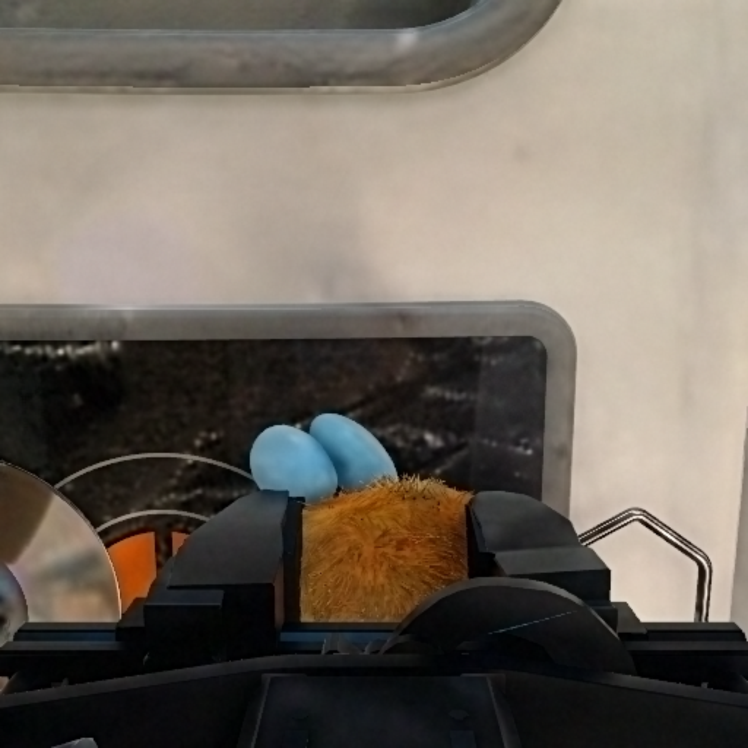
Pointing the fingers straight at the silver pot at 703,571 calls for a shift of 7 cm right and 1 cm down.
Only counting the approach direction, the silver pot at 703,571 is forward of the fingertip plane by 3 cm.
